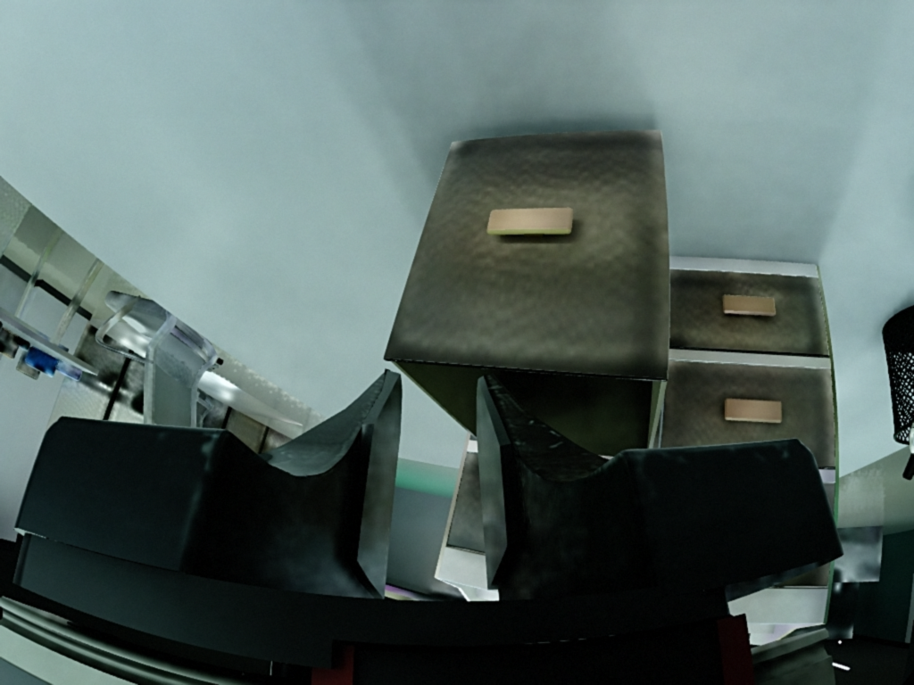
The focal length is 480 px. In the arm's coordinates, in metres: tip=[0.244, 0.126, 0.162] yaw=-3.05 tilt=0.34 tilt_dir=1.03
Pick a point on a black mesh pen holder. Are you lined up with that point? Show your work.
Black mesh pen holder: at (891, 331)
Where the gripper would land: (512, 74)
Offset right in the picture ≈ 0.338 m
Offset up in the picture ≈ -0.096 m
Picture right, in the arm's axes = (cos(yaw), sin(yaw)) = (cos(-3.05), sin(-3.05)) = (-0.996, -0.091)
Picture up, in the arm's axes = (-sin(yaw), cos(yaw)) = (0.091, -0.996)
Move = offset right × picture right + offset up × picture up = 0.338 × (-0.996, -0.091) + (-0.096) × (0.091, -0.996) = (-0.345, 0.065) m
Goal = tip + move = (0.244, 0.126) + (-0.345, 0.065) = (-0.101, 0.191) m
Length of the move = √((-0.345)² + 0.065²) = 0.351 m
Lined up (within 0.02 m)? 0.351 ≥ 0.02, so no
